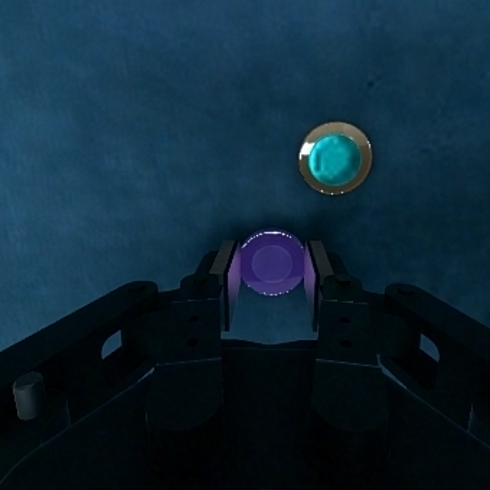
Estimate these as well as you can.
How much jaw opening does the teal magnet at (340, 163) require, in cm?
2.1 centimeters

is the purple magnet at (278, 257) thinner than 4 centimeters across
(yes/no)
yes

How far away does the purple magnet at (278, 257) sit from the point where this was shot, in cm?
15.2 centimeters

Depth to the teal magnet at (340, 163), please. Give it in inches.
5.5 inches

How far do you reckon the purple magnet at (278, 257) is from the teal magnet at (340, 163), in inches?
1.9 inches

